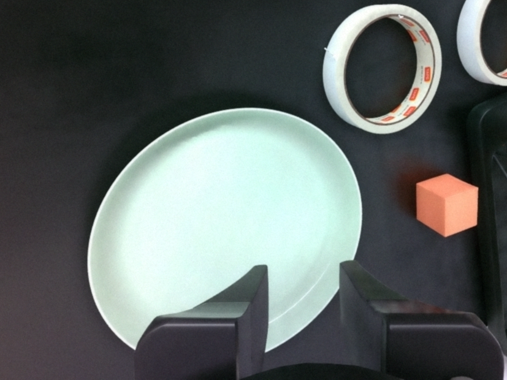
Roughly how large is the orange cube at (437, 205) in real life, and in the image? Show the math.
Real size ≈ 4.9 cm
Edge pixels: (416, 205), (477, 205)
Size in the image = 477 - 416 = 61 px
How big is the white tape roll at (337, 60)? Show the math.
Real size ≈ 9.0 cm
Edge pixels: (382, 4), (382, 133)
Size in the image = 133 - 4 = 129 px
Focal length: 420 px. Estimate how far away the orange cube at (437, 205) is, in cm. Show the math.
Distance = focal length · real size / size in the image = 420 · 4.9 / 61 = 33.7 cm
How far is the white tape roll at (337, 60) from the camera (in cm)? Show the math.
Distance = focal length · real size / size in the image = 420 · 9.0 / 129 = 29.3 cm
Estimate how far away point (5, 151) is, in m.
0.230
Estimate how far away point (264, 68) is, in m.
0.280
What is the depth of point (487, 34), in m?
0.355
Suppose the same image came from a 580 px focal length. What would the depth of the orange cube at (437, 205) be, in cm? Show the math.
Distance = focal length · real size / size in the image = 580 · 4.9 / 61 = 46.6 cm
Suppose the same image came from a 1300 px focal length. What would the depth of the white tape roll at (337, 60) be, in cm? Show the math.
Distance = focal length · real size / size in the image = 1300 · 9.0 / 129 = 90.7 cm
